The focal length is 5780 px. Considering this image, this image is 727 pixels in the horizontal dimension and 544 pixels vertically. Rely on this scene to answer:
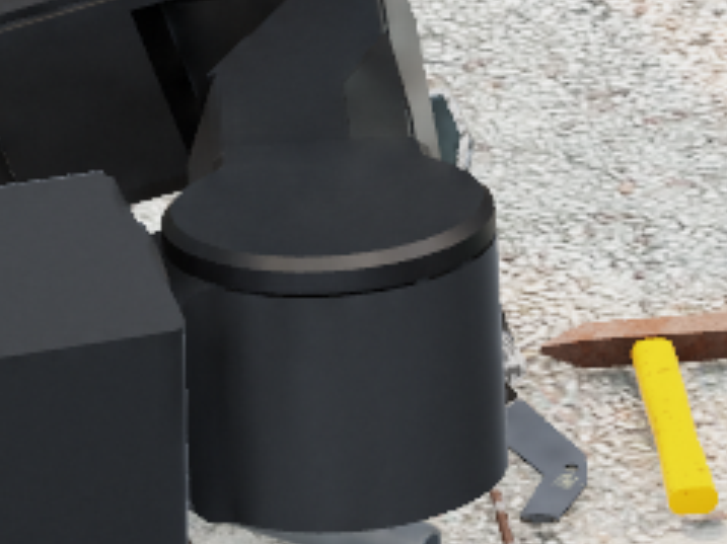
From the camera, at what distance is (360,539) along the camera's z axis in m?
2.577

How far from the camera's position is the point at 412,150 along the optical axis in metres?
2.112

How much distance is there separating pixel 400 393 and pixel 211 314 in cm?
7.2

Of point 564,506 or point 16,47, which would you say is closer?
point 16,47

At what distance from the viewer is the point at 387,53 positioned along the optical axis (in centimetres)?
225.0

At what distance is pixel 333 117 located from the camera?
2189 mm

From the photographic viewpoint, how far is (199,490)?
2054 millimetres

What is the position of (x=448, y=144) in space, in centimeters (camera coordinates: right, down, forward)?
(4.2, -6.2, 282.8)

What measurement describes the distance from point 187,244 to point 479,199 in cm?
10.7

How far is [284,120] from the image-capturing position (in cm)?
220.6

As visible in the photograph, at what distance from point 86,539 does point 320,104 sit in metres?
0.253

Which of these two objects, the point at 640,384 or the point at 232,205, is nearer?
the point at 232,205

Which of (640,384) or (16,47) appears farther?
(640,384)

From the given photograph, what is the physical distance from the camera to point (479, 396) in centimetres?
205.8

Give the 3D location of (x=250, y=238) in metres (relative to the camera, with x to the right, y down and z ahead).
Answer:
(-0.040, -0.012, 2.035)

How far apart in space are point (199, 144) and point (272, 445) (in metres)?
0.246

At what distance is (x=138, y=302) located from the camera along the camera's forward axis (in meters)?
2.004

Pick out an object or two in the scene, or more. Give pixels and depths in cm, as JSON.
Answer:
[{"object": "dark grey metal bracket", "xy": [521, 417], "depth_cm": 268.4}, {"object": "yellow handled hammer", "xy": [676, 442], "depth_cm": 264.9}]
